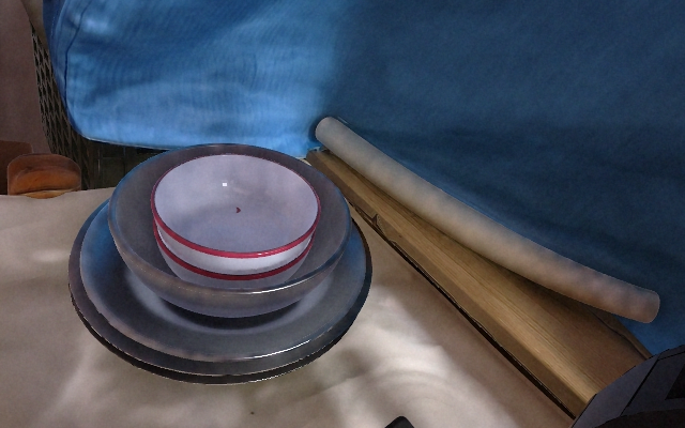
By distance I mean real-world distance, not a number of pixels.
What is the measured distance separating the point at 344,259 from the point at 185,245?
0.321 ft

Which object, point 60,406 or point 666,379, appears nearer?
point 666,379

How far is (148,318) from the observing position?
180 millimetres

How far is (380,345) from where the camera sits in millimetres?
240

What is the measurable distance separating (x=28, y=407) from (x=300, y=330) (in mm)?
127

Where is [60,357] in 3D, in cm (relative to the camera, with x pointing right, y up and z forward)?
(-14.2, -7.3, 19.4)

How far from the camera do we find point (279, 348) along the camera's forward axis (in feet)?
0.58

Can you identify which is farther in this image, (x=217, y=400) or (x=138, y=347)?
(x=217, y=400)

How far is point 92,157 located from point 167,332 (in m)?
0.16

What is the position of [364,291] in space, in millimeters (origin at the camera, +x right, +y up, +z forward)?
(13, -44, 219)

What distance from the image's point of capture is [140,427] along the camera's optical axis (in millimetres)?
176

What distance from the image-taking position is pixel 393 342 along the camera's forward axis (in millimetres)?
243

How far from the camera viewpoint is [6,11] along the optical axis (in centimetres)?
66.0

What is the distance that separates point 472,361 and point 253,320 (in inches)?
5.36

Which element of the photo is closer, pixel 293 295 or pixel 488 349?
pixel 293 295

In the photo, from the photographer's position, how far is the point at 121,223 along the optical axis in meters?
0.19

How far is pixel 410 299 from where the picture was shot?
0.898 ft
